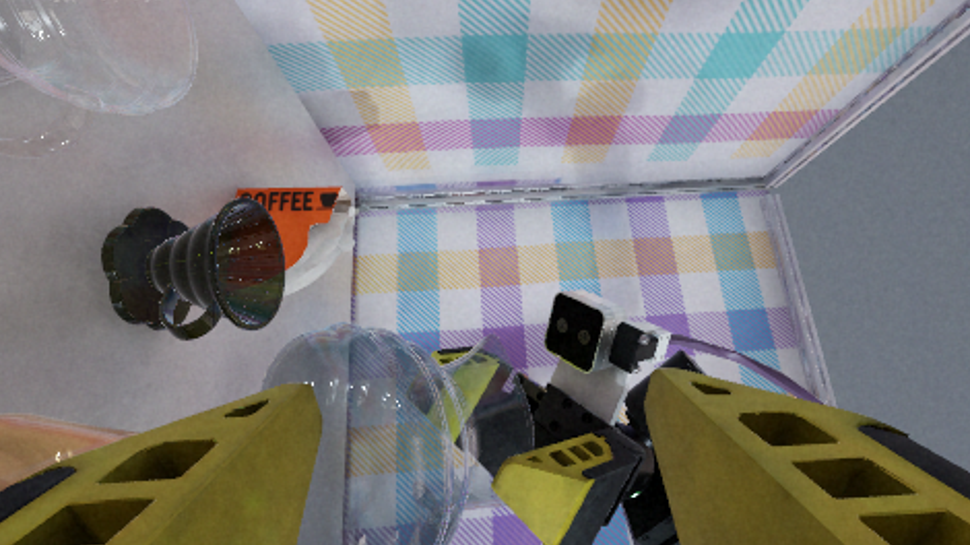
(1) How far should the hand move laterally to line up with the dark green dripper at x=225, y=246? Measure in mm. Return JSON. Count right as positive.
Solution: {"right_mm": -223}
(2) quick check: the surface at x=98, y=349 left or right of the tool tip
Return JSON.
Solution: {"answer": "left"}
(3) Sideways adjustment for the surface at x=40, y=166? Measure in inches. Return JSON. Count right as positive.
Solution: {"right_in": -10.7}
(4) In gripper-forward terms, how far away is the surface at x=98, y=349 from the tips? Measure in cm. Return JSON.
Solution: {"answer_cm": 18.1}
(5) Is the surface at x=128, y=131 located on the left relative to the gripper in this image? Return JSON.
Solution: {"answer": true}
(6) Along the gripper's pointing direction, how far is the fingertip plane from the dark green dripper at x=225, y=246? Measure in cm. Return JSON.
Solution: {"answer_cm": 28.2}
